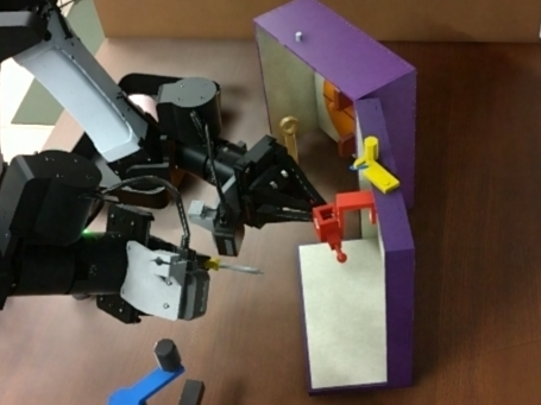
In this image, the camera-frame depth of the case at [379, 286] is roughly 0.982 m.
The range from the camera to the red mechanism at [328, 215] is 0.844 m.
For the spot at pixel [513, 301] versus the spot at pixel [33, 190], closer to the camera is the spot at pixel [33, 190].
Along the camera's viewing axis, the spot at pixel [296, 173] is 0.880 m out.
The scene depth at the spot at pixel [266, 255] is 1.054 m.
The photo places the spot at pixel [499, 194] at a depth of 1.083 m.
